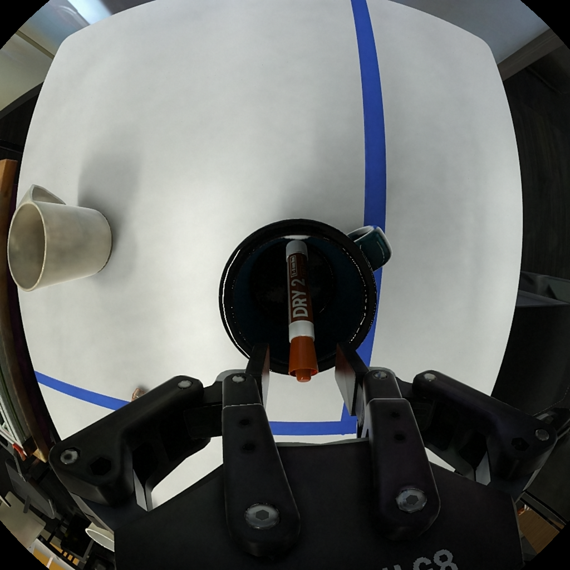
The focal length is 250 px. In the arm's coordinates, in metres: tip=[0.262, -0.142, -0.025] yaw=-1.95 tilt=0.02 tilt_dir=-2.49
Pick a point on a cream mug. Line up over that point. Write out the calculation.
Cream mug: pixel (55, 247)
Going straight down, the gripper lands at: (298, 338)
Gap right in the image ~ -0.197 m
Gap up in the image ~ 0.067 m
Image right, in the arm's axes = (cos(yaw), sin(yaw)) = (cos(-1.95), sin(-1.95)) = (-0.370, -0.929)
Image up, in the arm's axes = (-sin(yaw), cos(yaw)) = (0.929, -0.370)
Move = gap right * image right + gap up * image up = -0.197 * (-0.370, -0.929) + 0.067 * (0.929, -0.370) = (0.135, 0.158) m
Target = tip + move = (0.262, -0.142) + (0.135, 0.158) = (0.397, 0.016) m
Distance to move = sqrt(0.135**2 + 0.158**2) = 0.208 m
Lined up before the move (within 0.02 m)? 0.208 >= 0.02, so no
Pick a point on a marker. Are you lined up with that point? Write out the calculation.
Marker: pixel (299, 251)
Going straight down, the gripper lands at: (298, 338)
Gap right in the image ~ 0.005 m
Gap up in the image ~ 0.053 m
Image right, in the arm's axes = (cos(yaw), sin(yaw)) = (cos(-1.95), sin(-1.95)) = (-0.370, -0.929)
Image up, in the arm's axes = (-sin(yaw), cos(yaw)) = (0.929, -0.370)
Move = gap right * image right + gap up * image up = 0.005 * (-0.370, -0.929) + 0.053 * (0.929, -0.370) = (0.047, -0.024) m
Target = tip + move = (0.262, -0.142) + (0.047, -0.024) = (0.309, -0.166) m
Distance to move = sqrt(0.047**2 + (-0.024)**2) = 0.053 m
Lined up (within 0.02 m)? 0.053 >= 0.02, so no
